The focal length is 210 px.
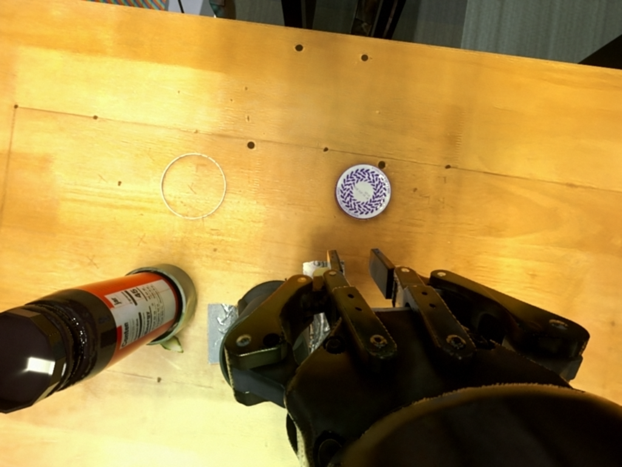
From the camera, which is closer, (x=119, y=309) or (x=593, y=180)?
(x=119, y=309)

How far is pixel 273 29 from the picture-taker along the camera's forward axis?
0.26 metres

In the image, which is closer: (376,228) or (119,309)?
(119,309)

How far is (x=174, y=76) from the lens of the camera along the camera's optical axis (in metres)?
0.26

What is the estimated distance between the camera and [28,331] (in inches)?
5.19

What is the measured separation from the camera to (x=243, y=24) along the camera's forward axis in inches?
10.19

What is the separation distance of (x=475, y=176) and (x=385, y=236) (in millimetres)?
128

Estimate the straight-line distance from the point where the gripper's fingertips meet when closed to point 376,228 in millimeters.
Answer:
96

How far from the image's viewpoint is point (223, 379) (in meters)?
0.25

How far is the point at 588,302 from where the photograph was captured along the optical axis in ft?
0.81

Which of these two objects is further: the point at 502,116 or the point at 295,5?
the point at 295,5

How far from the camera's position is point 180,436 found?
252mm

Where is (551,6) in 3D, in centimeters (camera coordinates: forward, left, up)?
(110.7, -125.9, 118.6)

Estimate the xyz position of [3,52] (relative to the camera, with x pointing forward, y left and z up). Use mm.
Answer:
(264, 385, 226)

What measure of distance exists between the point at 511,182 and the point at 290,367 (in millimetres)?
319

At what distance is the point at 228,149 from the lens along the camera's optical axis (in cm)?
25.7

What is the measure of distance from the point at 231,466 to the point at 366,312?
31.9 centimetres

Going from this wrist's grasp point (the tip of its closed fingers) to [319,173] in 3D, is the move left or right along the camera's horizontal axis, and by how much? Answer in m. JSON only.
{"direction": "left", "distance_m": 0.023}

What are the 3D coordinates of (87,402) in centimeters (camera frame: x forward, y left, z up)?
(25.5, 27.0, -20.4)

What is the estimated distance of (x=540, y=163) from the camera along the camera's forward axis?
9.81 inches

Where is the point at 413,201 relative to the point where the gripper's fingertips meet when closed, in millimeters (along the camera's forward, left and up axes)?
(80, -89, 60)

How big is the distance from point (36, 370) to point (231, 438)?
0.21 meters

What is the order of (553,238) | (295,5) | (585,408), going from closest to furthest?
(585,408), (553,238), (295,5)

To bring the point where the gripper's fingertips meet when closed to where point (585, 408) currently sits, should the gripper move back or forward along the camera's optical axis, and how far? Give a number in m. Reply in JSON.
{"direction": "back", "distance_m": 0.138}

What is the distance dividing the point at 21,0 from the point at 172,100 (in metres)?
0.23

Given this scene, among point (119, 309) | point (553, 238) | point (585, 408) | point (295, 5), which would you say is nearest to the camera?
point (585, 408)

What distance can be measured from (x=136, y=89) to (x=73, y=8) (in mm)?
131
